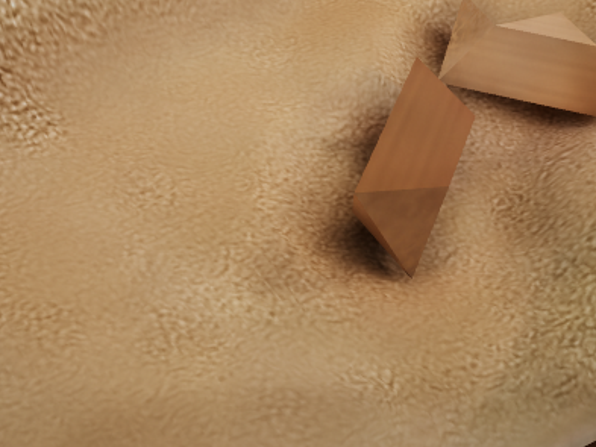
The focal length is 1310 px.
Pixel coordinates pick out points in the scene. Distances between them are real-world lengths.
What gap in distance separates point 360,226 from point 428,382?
0.173 feet

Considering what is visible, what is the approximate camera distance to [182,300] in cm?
31.6

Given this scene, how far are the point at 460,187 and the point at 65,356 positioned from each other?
0.122m

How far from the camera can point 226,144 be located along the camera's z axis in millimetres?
354

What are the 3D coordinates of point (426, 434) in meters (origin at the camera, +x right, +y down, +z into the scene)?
(0.030, 0.049, 0.306)

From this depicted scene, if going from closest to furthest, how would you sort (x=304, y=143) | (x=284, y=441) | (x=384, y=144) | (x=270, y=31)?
(x=284, y=441), (x=384, y=144), (x=304, y=143), (x=270, y=31)

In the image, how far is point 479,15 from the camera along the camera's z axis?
384mm

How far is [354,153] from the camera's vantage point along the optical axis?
0.365 meters

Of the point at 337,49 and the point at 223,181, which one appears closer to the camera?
the point at 223,181

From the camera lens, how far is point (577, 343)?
0.324m

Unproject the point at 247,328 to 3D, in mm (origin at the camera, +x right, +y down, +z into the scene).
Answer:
(-12, 25, 314)

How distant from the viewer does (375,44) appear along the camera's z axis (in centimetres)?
38.5

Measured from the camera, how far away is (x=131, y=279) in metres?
0.318

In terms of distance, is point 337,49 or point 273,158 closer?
point 273,158

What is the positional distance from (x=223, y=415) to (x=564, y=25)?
16.1 centimetres

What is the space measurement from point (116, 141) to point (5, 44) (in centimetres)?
3.8

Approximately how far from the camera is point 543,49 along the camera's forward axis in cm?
37.3
